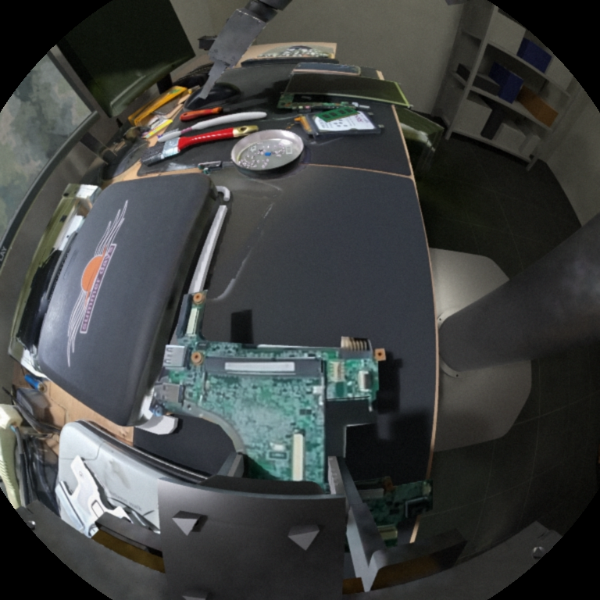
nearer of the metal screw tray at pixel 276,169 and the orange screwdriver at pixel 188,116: the metal screw tray
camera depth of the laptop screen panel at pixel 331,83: 352 mm
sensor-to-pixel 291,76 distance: 389 mm
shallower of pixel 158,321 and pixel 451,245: pixel 158,321
